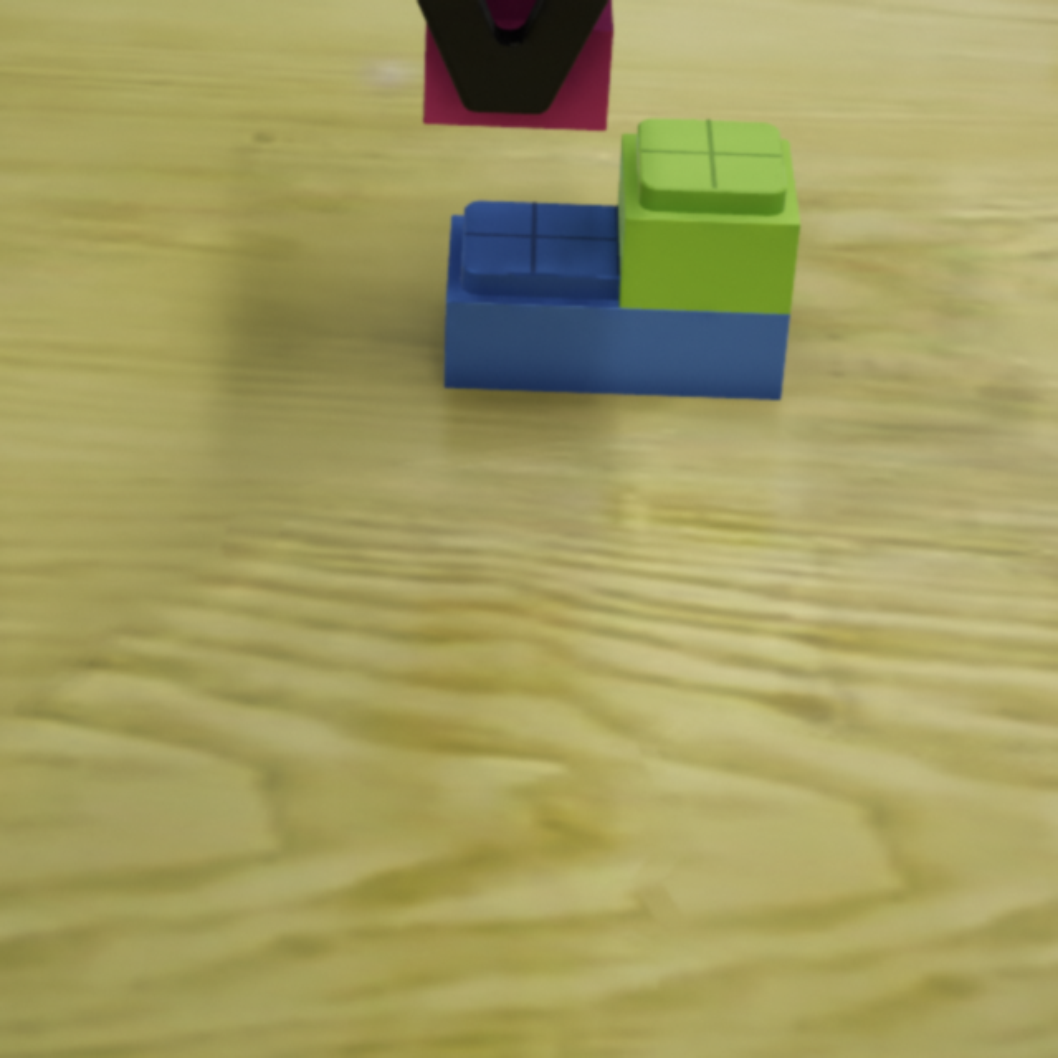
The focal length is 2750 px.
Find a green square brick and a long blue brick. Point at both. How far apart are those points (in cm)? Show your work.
Green square brick: at (673, 227), depth ≈ 49.8 cm
Long blue brick: at (519, 326), depth ≈ 51.1 cm
Offset in the image plane ≈ 3.3 cm
Depth offset = 51.1 - 49.8 = 1.3 cm
Straight-line distance = √(offset in the image plane² + depth offset²) = √(3.3² + 1.3²) = 3.5 cm
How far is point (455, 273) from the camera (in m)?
0.516
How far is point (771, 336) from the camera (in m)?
0.512
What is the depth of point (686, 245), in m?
0.500
